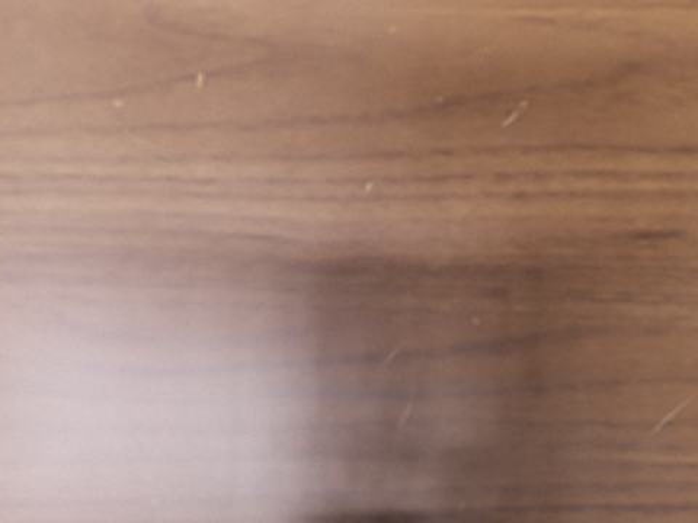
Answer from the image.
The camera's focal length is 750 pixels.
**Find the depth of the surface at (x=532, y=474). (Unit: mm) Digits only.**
197

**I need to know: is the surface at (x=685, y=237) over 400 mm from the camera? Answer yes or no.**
no

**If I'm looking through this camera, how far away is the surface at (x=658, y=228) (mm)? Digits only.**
199

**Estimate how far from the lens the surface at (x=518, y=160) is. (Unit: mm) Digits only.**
199

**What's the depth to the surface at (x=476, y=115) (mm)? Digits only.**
199

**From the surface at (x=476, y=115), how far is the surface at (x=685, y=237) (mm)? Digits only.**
63

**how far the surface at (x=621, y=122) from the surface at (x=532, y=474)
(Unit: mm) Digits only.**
95

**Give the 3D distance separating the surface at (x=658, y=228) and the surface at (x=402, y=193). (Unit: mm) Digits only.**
68

